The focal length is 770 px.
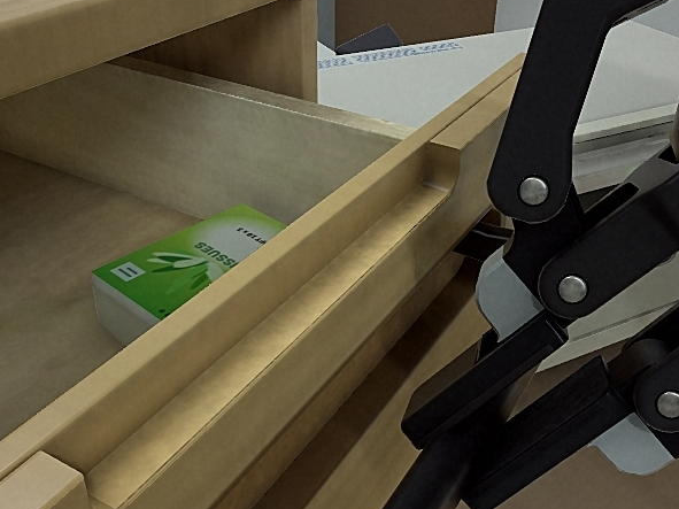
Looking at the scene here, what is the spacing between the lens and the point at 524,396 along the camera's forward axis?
0.55 meters

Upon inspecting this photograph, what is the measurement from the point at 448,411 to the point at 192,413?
49 millimetres

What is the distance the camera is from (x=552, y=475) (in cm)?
49.3

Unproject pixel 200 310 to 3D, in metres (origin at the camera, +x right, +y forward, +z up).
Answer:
(-0.024, 0.133, -0.010)

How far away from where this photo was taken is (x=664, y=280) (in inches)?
22.78

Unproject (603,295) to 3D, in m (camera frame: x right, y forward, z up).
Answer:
(0.047, 0.135, -0.007)

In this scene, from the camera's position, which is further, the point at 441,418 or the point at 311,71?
the point at 311,71

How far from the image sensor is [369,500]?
20.9cm

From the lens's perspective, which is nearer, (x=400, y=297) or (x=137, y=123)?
(x=400, y=297)

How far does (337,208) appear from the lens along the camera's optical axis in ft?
0.54

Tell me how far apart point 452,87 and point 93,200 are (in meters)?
0.26

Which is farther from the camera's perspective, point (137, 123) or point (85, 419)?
point (137, 123)

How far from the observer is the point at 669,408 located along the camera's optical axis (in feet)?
0.44

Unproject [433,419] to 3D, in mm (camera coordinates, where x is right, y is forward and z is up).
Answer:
(18, 148, -32)

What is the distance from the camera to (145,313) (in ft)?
0.84

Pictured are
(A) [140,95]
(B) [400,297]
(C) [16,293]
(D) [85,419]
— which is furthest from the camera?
(A) [140,95]

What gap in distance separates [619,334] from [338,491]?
0.45 metres

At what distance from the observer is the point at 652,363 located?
0.463 ft

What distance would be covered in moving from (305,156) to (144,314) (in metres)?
0.09

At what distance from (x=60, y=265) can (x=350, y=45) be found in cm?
93.5

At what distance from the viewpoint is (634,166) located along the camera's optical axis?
0.45m

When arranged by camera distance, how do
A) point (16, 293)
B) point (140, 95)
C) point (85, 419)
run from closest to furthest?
point (85, 419) → point (16, 293) → point (140, 95)

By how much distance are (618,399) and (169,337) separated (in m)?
0.08
